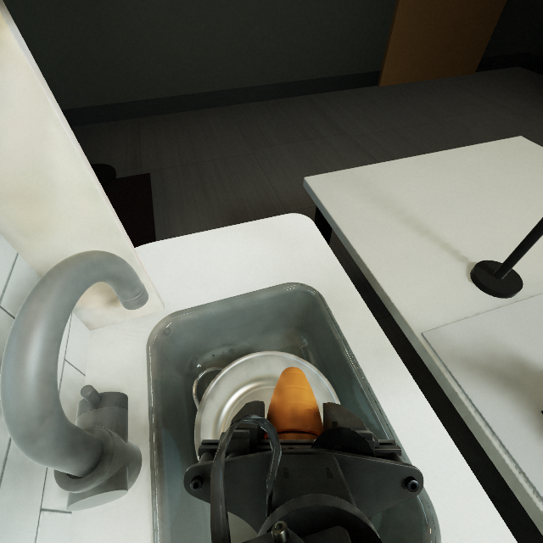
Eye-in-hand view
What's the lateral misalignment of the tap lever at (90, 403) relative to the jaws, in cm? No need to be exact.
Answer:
Should be 14 cm to the left.
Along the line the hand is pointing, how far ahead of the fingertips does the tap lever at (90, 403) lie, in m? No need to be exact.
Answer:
That'd be 0.01 m.
